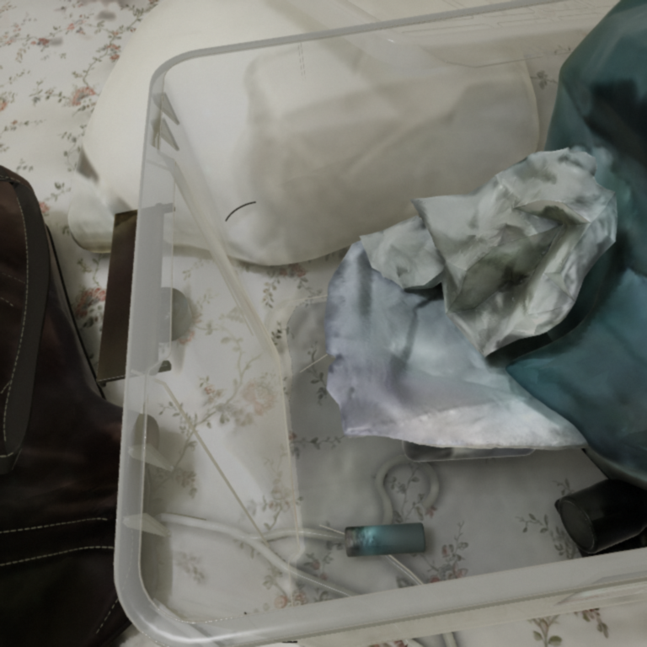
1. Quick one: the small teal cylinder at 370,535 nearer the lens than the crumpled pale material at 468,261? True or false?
False.
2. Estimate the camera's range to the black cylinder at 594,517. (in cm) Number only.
41.9
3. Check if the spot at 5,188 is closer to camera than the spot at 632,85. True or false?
False.
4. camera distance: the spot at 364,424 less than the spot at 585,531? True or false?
True.
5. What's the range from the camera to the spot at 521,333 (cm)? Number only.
35.9
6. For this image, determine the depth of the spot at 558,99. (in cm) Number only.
45.3
